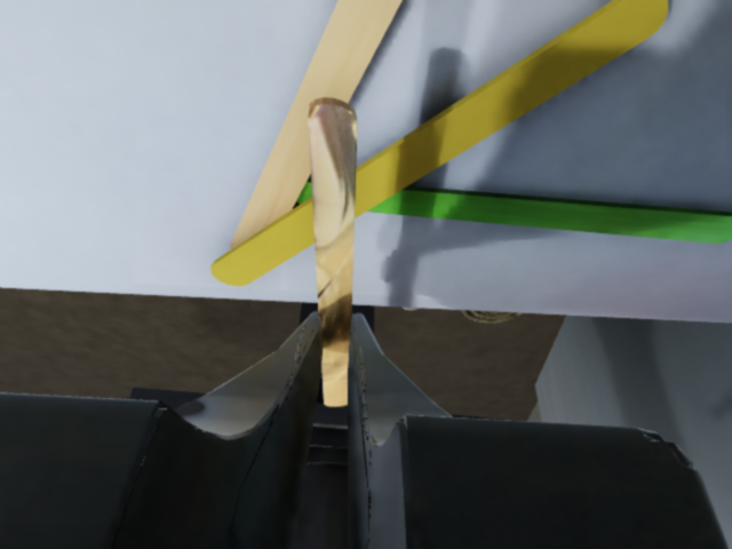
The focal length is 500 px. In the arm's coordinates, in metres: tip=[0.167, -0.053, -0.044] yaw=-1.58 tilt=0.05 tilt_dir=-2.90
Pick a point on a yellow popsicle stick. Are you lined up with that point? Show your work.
Yellow popsicle stick: pixel (482, 117)
Spot straight below the gripper: (341, 236)
Offset right in the picture ≈ 0.033 m
Offset up in the picture ≈ 0.050 m
Picture right, in the arm's axes = (cos(yaw), sin(yaw)) = (cos(-1.58), sin(-1.58)) = (-0.009, -1.000)
Picture up, in the arm's axes = (-sin(yaw), cos(yaw)) = (1.000, -0.009)
Move = offset right * picture right + offset up * picture up = 0.033 * (-0.009, -1.000) + 0.050 * (1.000, -0.009) = (0.050, -0.033) m
New position = tip + move = (0.167, -0.053) + (0.050, -0.033) = (0.217, -0.086) m
Distance to move = sqrt(0.050^2 + (-0.033)^2) = 0.060 m
Lined up (within 0.02 m)? 0.060 >= 0.02, so no
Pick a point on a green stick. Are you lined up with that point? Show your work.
Green stick: pixel (496, 211)
Spot straight below the gripper: (341, 236)
Offset right in the picture ≈ 0.045 m
Offset up in the picture ≈ 0.017 m
Picture right, in the arm's axes = (cos(yaw), sin(yaw)) = (cos(-1.58), sin(-1.58)) = (-0.009, -1.000)
Picture up, in the arm's axes = (-sin(yaw), cos(yaw)) = (1.000, -0.009)
Move = offset right * picture right + offset up * picture up = 0.045 * (-0.009, -1.000) + 0.017 * (1.000, -0.009) = (0.017, -0.045) m
New position = tip + move = (0.167, -0.053) + (0.017, -0.045) = (0.184, -0.098) m
Distance to move = sqrt(0.017^2 + (-0.045)^2) = 0.048 m
Lined up (within 0.02 m)? 0.048 >= 0.02, so no
